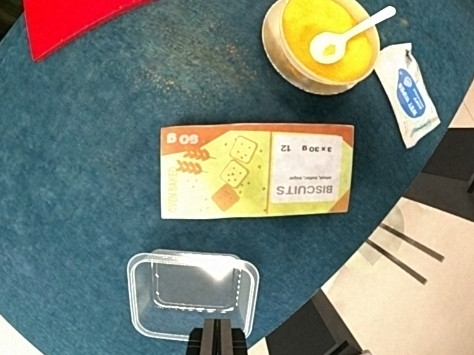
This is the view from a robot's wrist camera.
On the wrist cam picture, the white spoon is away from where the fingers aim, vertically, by 19.9 centimeters up.
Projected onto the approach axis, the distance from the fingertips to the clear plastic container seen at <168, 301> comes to 19.7 centimeters.
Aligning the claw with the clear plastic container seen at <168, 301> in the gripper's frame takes 7.2 centimeters left and 11.1 centimeters down.
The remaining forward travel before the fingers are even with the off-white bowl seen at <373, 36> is 15.2 centimeters.
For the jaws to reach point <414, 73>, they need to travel 26.7 centimeters right, 20.8 centimeters up and 19.1 centimeters forward.
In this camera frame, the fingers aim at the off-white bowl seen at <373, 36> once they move up.
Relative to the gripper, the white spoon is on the right.
